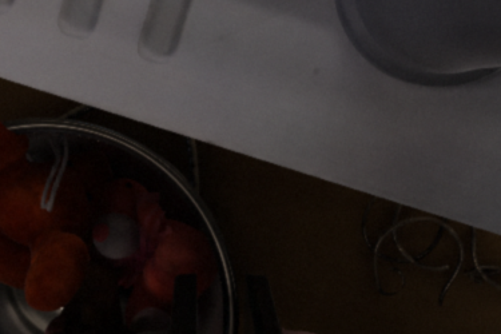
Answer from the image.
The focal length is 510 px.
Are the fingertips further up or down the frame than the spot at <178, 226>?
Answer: down
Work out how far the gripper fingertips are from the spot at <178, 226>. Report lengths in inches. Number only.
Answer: 1.5
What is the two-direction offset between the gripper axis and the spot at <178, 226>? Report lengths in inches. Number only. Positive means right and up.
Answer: -0.6, 0.5
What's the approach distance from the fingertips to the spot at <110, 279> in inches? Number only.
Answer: 1.0
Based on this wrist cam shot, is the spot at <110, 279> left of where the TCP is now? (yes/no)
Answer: yes
